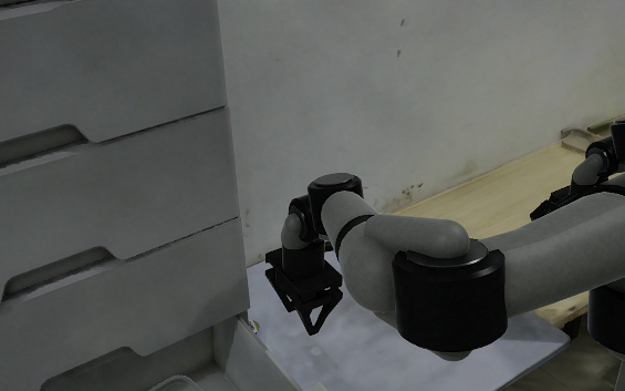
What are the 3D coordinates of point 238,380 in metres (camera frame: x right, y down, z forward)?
(-0.109, 0.271, 1.023)

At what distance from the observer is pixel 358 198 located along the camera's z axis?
29.18 inches

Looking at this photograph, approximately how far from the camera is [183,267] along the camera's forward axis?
87.2cm

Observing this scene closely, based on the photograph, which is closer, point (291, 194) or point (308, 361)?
point (308, 361)

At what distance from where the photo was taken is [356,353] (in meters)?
1.127

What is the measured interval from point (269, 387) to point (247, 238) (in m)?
0.412

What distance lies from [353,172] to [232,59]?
0.382 meters

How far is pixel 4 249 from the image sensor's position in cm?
72.7

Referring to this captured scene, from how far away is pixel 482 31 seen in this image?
144.4cm

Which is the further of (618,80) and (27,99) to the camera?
(618,80)

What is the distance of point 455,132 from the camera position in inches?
60.10

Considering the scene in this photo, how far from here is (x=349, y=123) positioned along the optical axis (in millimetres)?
1333

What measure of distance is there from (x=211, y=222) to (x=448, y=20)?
29.27 inches

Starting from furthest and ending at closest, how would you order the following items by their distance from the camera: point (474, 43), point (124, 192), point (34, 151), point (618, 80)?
point (618, 80) > point (474, 43) > point (124, 192) > point (34, 151)

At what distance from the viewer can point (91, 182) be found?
753mm

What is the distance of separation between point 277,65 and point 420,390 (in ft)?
1.886

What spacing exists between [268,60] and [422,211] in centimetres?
53.6

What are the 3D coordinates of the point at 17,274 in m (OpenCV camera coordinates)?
(-0.315, 0.084, 0.745)

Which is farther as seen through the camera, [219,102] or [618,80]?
[618,80]

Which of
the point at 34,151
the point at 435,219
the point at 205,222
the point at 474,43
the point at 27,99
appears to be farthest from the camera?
the point at 474,43

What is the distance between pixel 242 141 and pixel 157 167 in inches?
16.59

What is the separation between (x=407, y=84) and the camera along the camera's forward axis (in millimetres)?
1381

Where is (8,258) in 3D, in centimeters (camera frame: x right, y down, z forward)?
(-31.9, 6.6, 73.3)
